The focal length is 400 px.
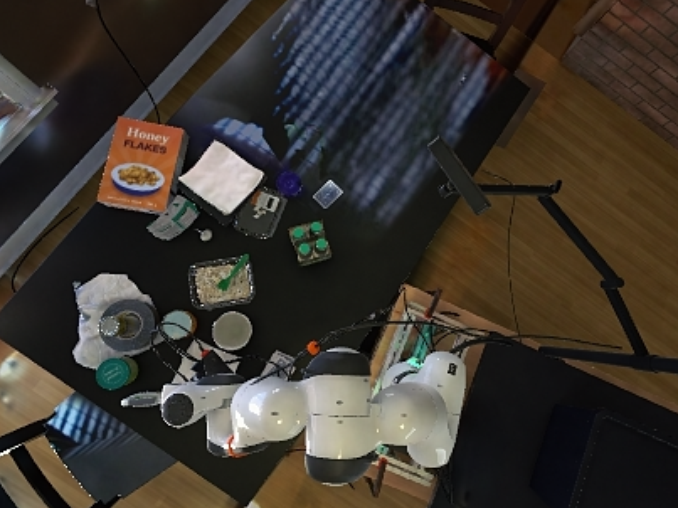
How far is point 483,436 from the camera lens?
4.072 ft

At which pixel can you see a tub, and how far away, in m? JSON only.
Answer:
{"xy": [582, 473], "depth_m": 1.014}

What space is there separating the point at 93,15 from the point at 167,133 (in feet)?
2.21

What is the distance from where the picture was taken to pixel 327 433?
2.073 ft

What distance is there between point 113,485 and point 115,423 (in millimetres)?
212

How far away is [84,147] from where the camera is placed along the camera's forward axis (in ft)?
6.54

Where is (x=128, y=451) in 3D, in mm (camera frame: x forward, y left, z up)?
(1502, 752, -716)

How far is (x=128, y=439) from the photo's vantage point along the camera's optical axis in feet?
4.95

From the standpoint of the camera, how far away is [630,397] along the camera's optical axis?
4.247 feet

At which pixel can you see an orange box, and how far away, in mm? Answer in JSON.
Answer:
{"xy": [130, 175], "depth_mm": 1324}

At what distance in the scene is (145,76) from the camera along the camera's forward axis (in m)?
2.04

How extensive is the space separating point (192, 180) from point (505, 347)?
1141 millimetres

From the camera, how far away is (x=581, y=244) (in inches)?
35.55

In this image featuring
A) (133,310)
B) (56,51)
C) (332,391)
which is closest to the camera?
(332,391)

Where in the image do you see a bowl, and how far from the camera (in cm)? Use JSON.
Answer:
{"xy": [226, 337], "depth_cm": 129.5}

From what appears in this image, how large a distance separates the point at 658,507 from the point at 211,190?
1576 millimetres

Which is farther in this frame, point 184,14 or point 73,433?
point 184,14

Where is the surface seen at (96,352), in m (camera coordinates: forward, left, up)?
(1.282, 0.731, -0.302)

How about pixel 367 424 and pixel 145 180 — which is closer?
pixel 367 424

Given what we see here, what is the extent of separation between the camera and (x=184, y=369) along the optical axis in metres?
1.29
